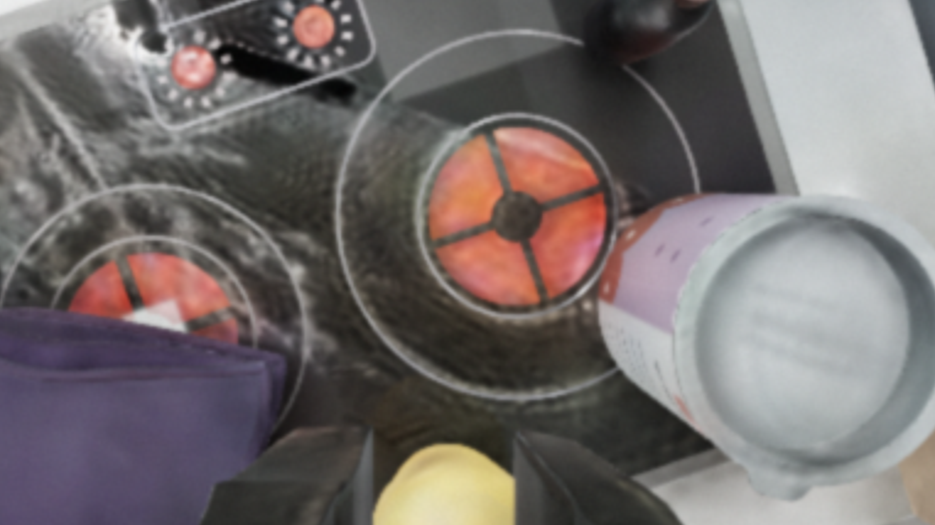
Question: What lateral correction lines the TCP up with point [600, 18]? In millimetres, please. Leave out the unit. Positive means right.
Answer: +46

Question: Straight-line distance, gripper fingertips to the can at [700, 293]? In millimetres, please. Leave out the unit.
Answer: 71

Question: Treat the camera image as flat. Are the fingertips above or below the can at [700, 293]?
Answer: below

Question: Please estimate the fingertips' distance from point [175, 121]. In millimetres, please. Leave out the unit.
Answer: 127

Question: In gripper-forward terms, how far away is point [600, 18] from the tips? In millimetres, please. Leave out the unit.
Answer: 55

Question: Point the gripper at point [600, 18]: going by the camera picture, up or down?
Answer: up

